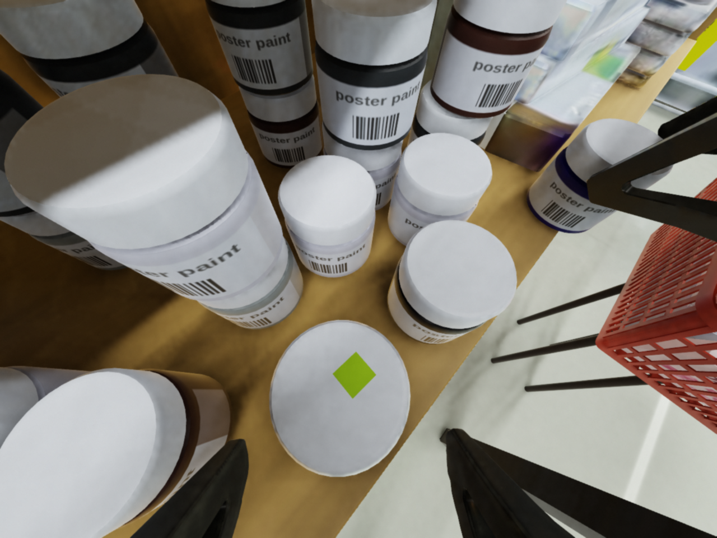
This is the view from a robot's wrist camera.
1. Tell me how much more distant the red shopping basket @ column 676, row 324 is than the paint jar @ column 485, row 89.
About 15.0 cm.
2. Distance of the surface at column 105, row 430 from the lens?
About 7.6 cm.
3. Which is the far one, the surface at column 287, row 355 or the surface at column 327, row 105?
The surface at column 327, row 105.
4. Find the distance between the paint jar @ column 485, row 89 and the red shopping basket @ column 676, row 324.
About 35.4 cm.
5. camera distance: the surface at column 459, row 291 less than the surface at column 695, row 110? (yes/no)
Yes.
